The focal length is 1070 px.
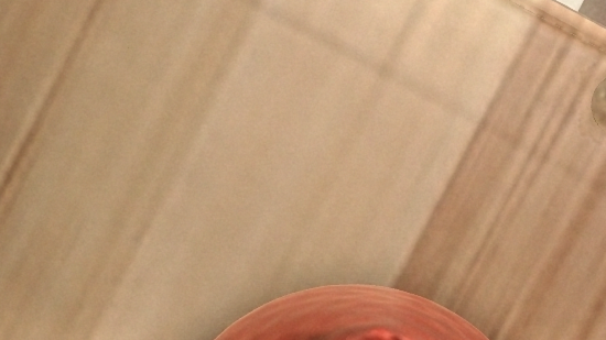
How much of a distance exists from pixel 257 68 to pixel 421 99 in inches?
0.80

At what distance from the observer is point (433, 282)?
13.0 cm

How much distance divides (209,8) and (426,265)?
4.1 centimetres

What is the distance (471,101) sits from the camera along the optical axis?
12.9cm

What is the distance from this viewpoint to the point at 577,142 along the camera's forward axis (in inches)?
5.06

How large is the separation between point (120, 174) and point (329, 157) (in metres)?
0.026

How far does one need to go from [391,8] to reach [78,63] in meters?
0.038

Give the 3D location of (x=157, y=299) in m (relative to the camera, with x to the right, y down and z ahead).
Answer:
(-0.018, 0.016, 0.132)

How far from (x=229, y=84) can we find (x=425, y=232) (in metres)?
0.030

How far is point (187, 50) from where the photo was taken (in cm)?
13.1

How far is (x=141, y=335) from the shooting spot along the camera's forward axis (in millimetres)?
132

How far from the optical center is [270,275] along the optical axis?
0.429 feet

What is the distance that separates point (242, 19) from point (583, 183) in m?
0.046

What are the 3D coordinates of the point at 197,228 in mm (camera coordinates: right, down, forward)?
(-13, 7, 131)

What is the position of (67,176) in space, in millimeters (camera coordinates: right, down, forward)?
(-28, 1, 132)

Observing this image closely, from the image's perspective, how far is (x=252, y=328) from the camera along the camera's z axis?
0.351 feet

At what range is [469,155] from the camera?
0.424 ft

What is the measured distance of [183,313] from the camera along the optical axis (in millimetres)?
131
